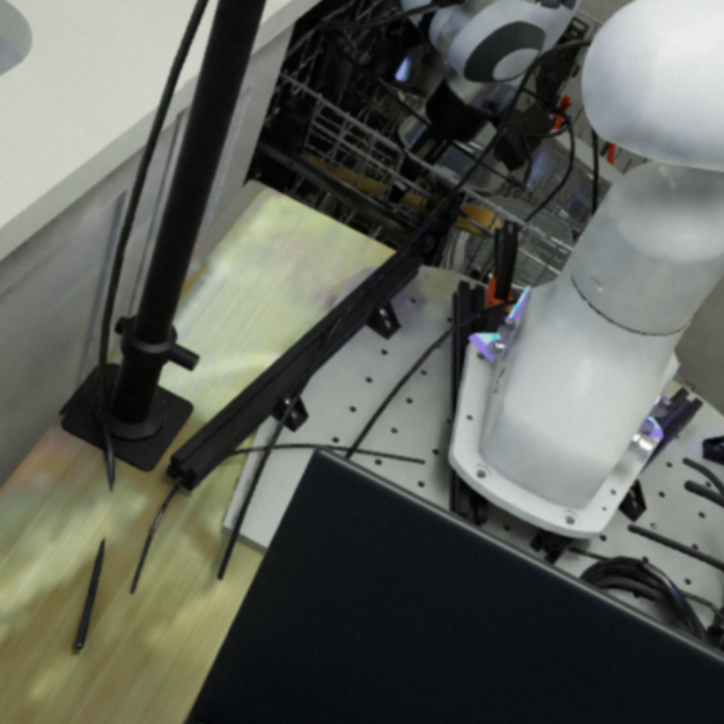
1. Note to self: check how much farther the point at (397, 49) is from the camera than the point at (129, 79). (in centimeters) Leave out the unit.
63.4
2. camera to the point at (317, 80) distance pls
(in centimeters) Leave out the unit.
173.9
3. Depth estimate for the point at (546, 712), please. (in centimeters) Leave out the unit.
65.4
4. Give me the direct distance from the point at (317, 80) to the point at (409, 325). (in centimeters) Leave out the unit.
68.5
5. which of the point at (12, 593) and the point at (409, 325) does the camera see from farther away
point at (409, 325)
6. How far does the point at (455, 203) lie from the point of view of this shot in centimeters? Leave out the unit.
147.4
